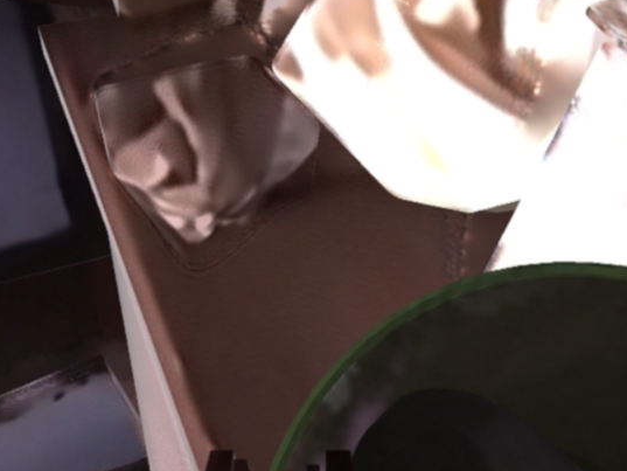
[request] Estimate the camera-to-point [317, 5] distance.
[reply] 0.372 metres
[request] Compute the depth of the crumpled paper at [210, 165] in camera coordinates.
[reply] 0.350 metres
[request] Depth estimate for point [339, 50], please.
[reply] 0.365 metres
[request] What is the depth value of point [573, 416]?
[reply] 0.204 metres
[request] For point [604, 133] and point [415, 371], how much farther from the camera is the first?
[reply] 0.070 metres
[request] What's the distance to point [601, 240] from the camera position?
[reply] 0.261 metres
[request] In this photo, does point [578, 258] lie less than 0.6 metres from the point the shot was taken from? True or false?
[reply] true
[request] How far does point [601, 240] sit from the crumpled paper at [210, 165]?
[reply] 0.151 metres
